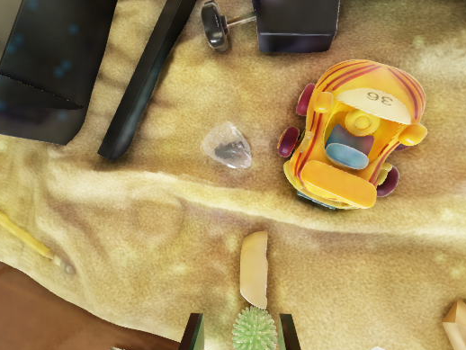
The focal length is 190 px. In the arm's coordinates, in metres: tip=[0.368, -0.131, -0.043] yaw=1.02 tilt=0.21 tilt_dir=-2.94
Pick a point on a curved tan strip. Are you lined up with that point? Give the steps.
Curved tan strip: at (254, 287)
Where the gripper would land: (252, 279)
Gap right in the picture ≈ 0.001 m
Gap up in the picture ≈ -0.006 m
Picture right, in the arm's axes = (cos(yaw), sin(yaw)) = (cos(1.02), sin(1.02)) = (0.523, 0.852)
Picture up, in the arm's axes = (-sin(yaw), cos(yaw)) = (-0.852, 0.523)
Move = gap right × picture right + gap up × picture up = 0.001 × (0.523, 0.852) + (-0.006) × (-0.852, 0.523) = (0.006, -0.002) m
Target = tip + move = (0.368, -0.131) + (0.006, -0.002) = (0.374, -0.133) m
Length of the move = √(0.006² + (-0.002)²) = 0.006 m
Lined up (within 0.02 m)? 0.006 < 0.02, so yes
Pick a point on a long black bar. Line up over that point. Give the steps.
Long black bar: at (153, 54)
Where the gripper would land: (252, 279)
Gap right in the picture ≈ -0.098 m
Gap up in the picture ≈ 0.212 m
Picture right, in the arm's axes = (cos(yaw), sin(yaw)) = (cos(1.02), sin(1.02)) = (0.523, 0.852)
Picture up, in the arm's axes = (-sin(yaw), cos(yaw)) = (-0.852, 0.523)
Move = gap right × picture right + gap up × picture up = -0.098 × (0.523, 0.852) + 0.212 × (-0.852, 0.523) = (-0.232, 0.027) m
Target = tip + move = (0.368, -0.131) + (-0.232, 0.027) = (0.136, -0.104) m
Length of the move = √((-0.232)² + 0.027²) = 0.234 m
Already lined up (within 0.02 m)? 0.234 ≥ 0.02, so no
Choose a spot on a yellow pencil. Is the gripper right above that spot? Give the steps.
Yellow pencil: at (31, 242)
Where the gripper would land: (252, 279)
Gap right in the picture ≈ -0.251 m
Gap up in the picture ≈ 0.016 m
Picture right, in the arm's axes = (cos(yaw), sin(yaw)) = (cos(1.02), sin(1.02)) = (0.523, 0.852)
Picture up, in the arm's axes = (-sin(yaw), cos(yaw)) = (-0.852, 0.523)
Move = gap right × picture right + gap up × picture up = -0.251 × (0.523, 0.852) + 0.016 × (-0.852, 0.523) = (-0.145, -0.205) m
Target = tip + move = (0.368, -0.131) + (-0.145, -0.205) = (0.223, -0.336) m
Length of the move = √((-0.145)² + (-0.205)²) = 0.251 m
Lined up (within 0.02 m)? 0.251 ≥ 0.02, so no
